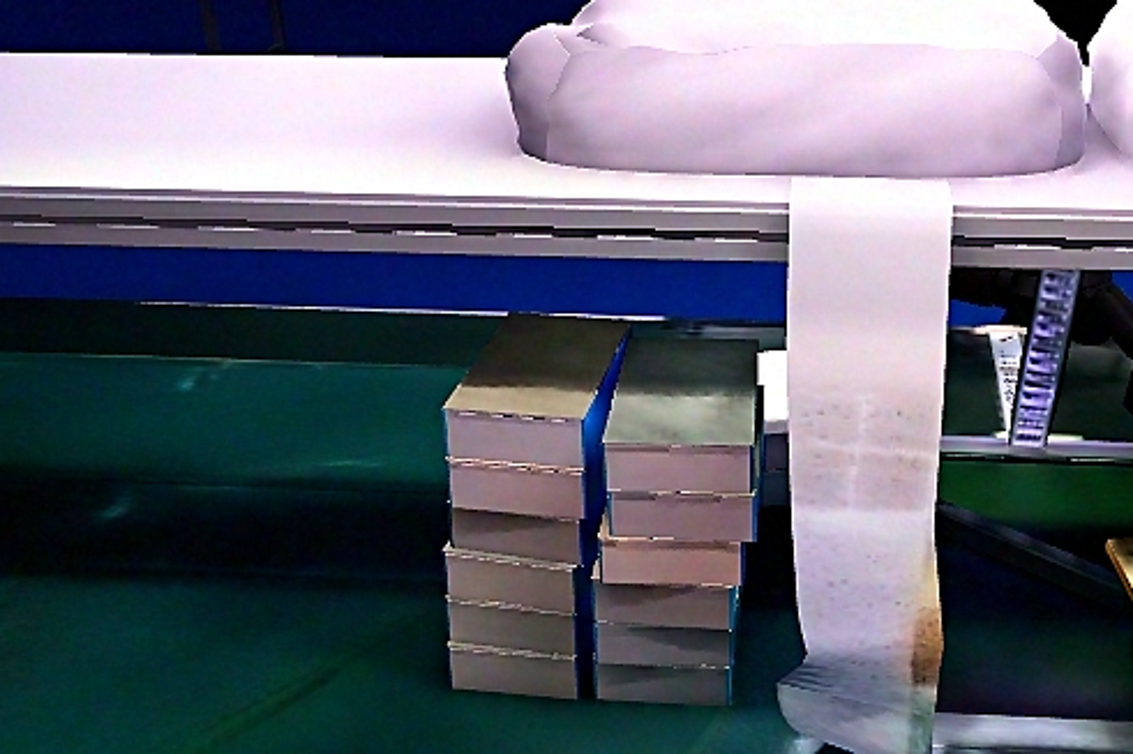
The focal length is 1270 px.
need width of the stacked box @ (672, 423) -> 0.111 m
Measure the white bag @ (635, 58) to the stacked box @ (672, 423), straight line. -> 0.268 m
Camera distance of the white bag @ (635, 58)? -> 0.903 m
